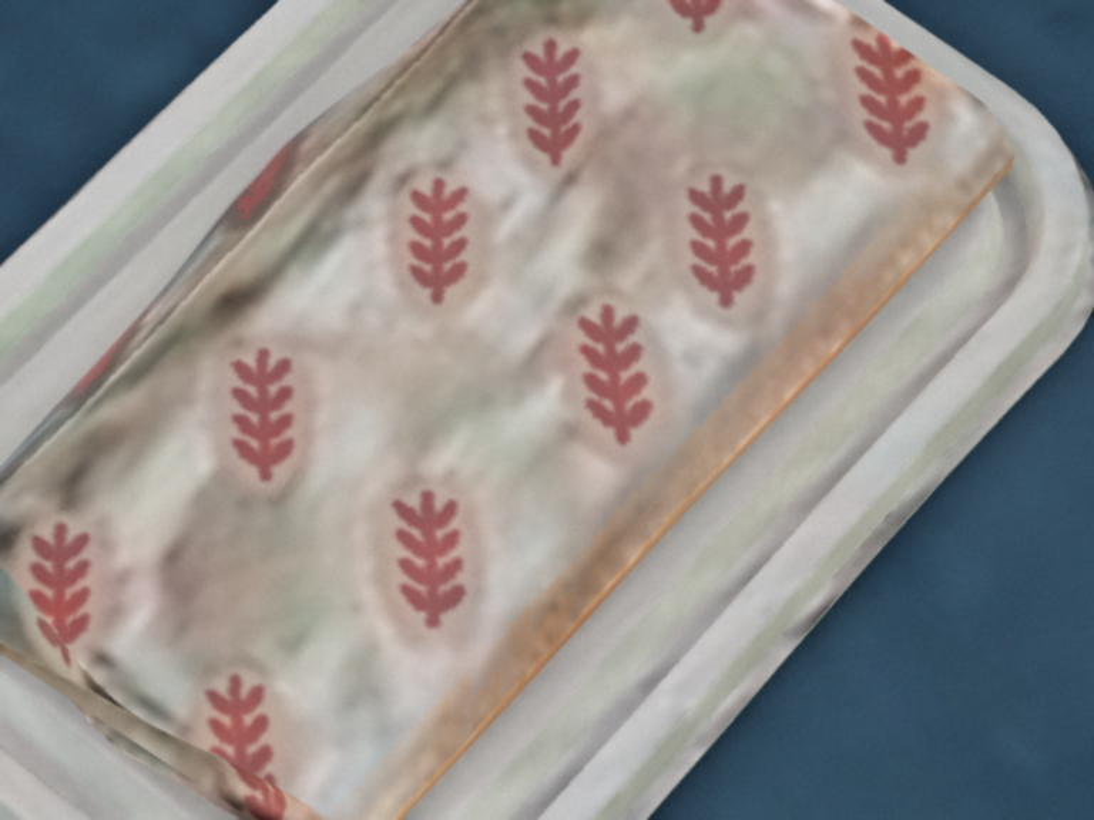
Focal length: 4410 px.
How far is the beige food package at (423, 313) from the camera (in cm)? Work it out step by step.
Real size ≈ 7.9 cm
Edges: (263, 163), (662, 537)
Size in pixels = √((662 - 263)² + (537 - 163)²) = 547 px
Depth = focal length · real size / size in pixels = 4410 · 7.9 / 547 = 63.7 cm
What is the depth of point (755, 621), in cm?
60.3
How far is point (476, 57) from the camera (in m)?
0.626
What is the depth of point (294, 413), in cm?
59.7
